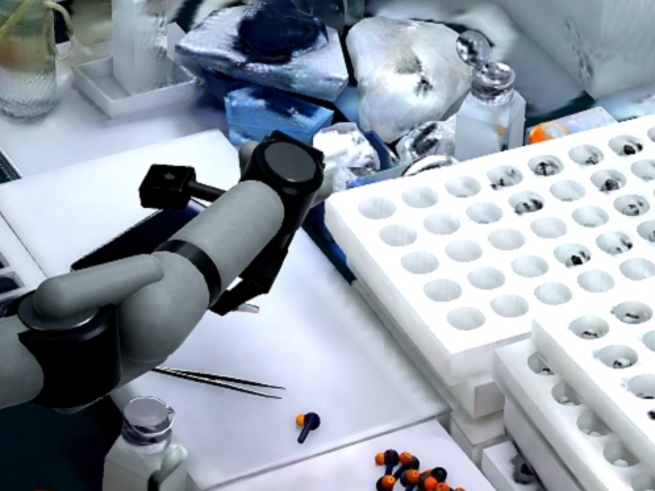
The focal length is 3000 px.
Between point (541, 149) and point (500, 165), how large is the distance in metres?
0.050

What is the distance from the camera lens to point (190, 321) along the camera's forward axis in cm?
235.4

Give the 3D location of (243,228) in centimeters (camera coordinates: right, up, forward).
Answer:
(-6.8, 1.4, 243.5)

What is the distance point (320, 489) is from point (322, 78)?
2.091 ft

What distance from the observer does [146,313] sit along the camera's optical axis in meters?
2.325

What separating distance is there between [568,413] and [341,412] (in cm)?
24.7

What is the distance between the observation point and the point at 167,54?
319.9cm

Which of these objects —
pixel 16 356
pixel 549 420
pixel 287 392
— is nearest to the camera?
pixel 16 356

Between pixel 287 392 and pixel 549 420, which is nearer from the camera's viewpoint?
pixel 549 420

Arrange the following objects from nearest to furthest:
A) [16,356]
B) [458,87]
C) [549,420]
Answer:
[16,356] < [549,420] < [458,87]

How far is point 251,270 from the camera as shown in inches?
103.51

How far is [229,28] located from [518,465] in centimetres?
73.0

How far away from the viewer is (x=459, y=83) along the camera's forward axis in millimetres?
3186

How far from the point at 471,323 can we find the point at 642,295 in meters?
0.173

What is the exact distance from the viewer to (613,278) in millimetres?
2758

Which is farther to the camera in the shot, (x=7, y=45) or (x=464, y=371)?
(x=7, y=45)

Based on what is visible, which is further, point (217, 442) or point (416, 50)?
point (416, 50)

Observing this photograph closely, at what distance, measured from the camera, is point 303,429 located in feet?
8.807

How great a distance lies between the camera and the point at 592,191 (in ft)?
9.389

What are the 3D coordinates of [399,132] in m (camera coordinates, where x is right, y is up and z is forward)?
(0.075, 0.118, 3.129)

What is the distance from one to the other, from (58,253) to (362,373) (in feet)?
1.104

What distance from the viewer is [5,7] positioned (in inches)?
120.52

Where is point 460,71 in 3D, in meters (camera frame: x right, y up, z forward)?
(0.142, 0.184, 3.192)
